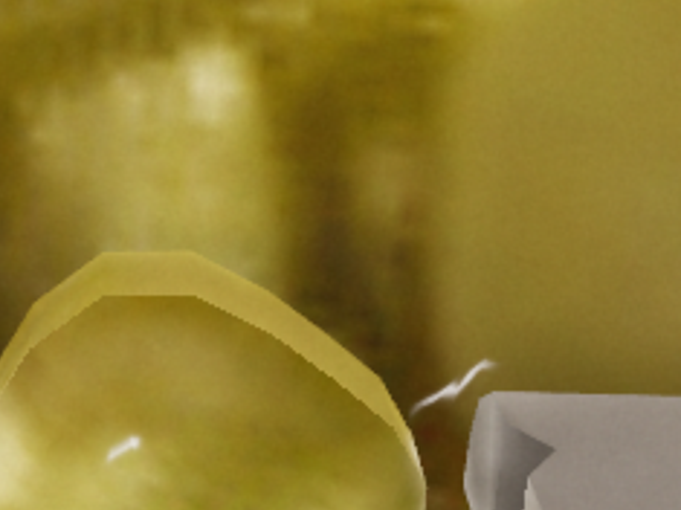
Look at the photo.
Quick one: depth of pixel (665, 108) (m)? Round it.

0.09 meters.

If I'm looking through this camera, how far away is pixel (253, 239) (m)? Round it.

Approximately 0.09 meters.

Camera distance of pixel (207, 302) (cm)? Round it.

It's roughly 9 centimeters from the lens.

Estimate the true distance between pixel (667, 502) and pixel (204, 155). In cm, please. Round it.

Roughly 3 centimeters.

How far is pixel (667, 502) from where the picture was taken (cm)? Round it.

Around 8 centimeters.

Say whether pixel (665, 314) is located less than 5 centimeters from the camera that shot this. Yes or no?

no

